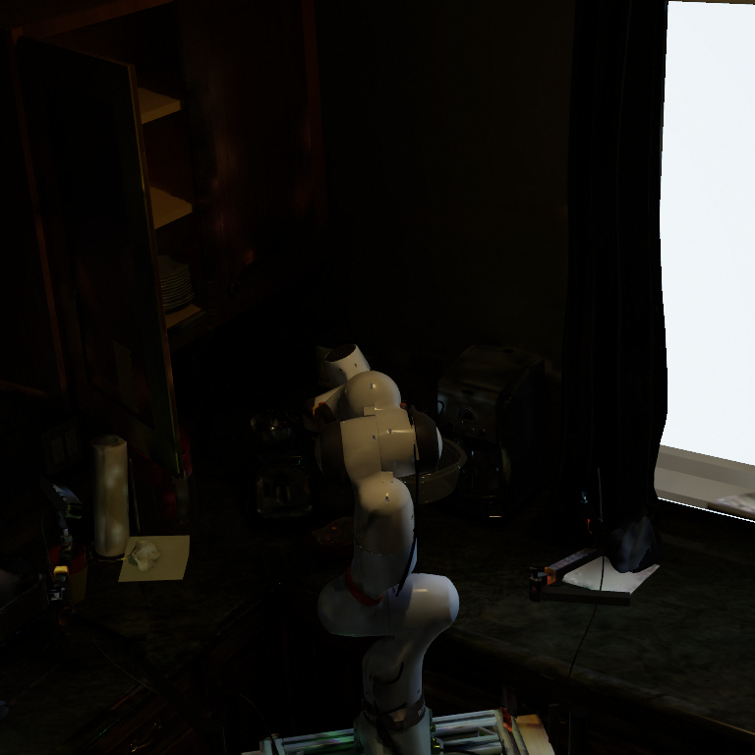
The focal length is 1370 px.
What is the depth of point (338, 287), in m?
3.53
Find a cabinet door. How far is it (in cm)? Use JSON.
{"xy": [95, 315], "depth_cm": 259.5}
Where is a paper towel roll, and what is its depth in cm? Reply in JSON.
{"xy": [111, 461], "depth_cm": 311.5}
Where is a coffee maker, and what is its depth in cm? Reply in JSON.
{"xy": [479, 381], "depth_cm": 314.5}
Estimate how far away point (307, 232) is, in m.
3.35
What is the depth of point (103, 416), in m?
2.70
